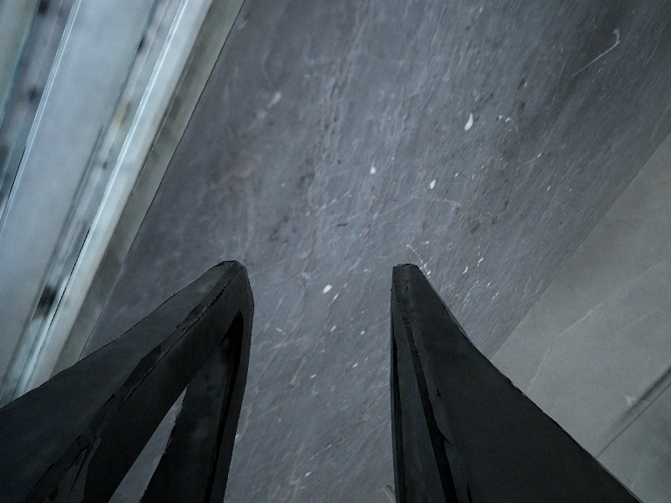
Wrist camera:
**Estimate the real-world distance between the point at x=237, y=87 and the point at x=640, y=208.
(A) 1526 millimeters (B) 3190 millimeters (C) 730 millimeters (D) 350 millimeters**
C

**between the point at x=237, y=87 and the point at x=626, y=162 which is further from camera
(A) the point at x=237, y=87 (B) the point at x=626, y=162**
B

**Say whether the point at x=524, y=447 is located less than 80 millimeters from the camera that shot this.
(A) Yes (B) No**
A

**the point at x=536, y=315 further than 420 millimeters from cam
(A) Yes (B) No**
A

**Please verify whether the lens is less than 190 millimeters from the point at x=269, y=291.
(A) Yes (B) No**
B

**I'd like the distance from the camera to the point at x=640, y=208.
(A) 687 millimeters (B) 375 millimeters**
A

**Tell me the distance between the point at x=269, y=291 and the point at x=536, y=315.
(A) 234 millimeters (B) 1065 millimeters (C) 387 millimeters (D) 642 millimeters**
D

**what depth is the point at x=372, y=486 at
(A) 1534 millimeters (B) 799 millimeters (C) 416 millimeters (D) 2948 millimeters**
B

